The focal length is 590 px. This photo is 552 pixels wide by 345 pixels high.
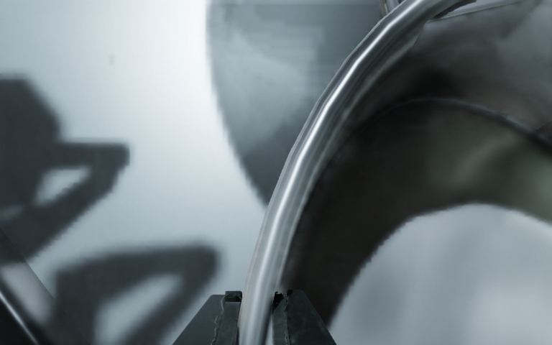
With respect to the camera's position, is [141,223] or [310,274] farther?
[141,223]

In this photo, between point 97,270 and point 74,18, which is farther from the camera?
point 74,18

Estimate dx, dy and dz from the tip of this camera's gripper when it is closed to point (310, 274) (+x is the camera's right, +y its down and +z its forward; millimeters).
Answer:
(11, -1, 42)

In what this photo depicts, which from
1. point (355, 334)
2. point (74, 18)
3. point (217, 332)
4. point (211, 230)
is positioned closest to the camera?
point (217, 332)

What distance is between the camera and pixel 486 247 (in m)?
0.14

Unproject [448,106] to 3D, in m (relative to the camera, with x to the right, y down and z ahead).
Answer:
(0.043, -0.017, 0.149)

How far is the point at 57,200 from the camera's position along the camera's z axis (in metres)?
0.24

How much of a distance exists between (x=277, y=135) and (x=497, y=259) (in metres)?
0.11

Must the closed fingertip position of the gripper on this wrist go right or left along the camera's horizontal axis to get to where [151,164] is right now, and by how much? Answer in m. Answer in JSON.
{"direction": "left", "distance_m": 0.047}

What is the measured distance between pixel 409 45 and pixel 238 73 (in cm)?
14.7

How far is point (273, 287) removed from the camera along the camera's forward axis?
0.281ft

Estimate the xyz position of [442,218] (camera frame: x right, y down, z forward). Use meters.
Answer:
(0.041, 0.011, 0.145)

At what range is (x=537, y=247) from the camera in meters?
0.14

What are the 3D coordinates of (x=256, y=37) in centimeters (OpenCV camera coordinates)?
(-0.8, -5.6, 24.5)

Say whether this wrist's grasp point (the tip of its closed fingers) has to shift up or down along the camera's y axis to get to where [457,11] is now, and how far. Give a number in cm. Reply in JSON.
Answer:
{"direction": "up", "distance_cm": 5.1}

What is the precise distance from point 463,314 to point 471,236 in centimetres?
1.9

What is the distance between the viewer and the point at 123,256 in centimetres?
23.3

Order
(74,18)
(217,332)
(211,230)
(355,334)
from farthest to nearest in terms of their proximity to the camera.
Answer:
(74,18) > (211,230) > (355,334) > (217,332)

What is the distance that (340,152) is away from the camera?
14.6 centimetres

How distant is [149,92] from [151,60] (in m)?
0.01

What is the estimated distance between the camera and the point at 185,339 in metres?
0.08

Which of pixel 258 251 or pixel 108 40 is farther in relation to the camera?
pixel 108 40

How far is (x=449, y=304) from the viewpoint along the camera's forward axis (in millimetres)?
141

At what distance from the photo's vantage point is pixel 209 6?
0.817 ft

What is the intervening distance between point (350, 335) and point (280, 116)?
0.12m

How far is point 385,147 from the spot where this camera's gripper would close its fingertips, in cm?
6.4

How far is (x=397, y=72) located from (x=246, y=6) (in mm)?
143
